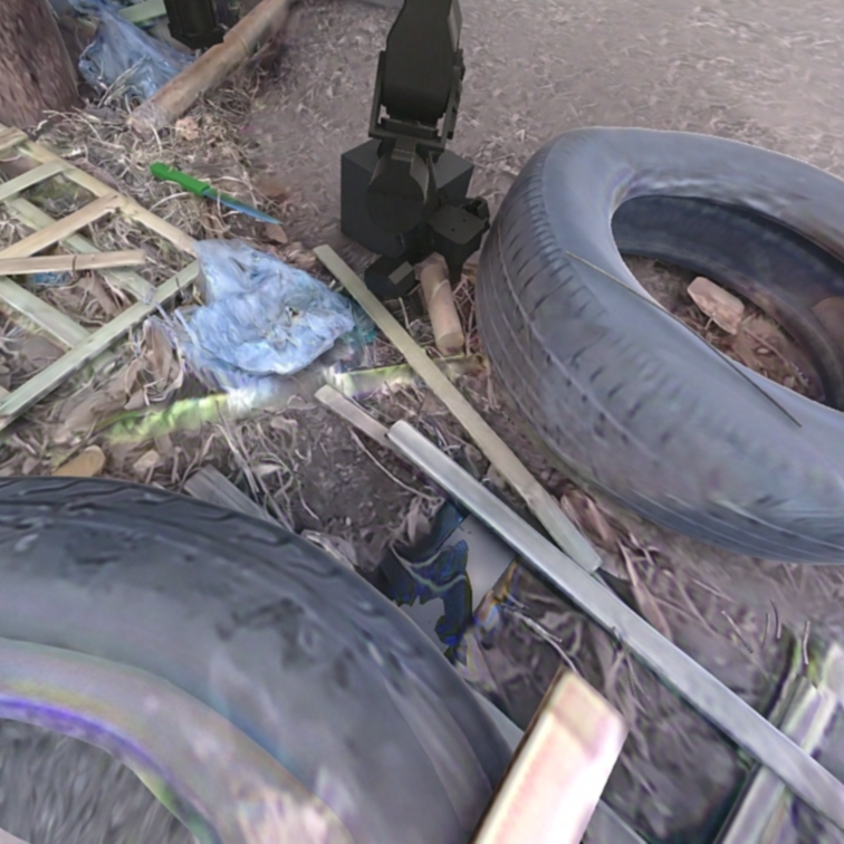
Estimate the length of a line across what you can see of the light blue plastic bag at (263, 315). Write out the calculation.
True size ≈ 18.6 cm
Edges: (198, 267), (318, 355)
Size in the image = √((318 - 198)² + (355 - 267)²) = 149 px
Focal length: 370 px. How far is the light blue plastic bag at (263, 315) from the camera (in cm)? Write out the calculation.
Distance from the camera = focal length × true size / size in the image = 370 × 18.6 / 149 = 46.2 cm
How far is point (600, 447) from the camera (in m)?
0.349
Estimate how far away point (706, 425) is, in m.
0.281
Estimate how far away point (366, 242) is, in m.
0.602
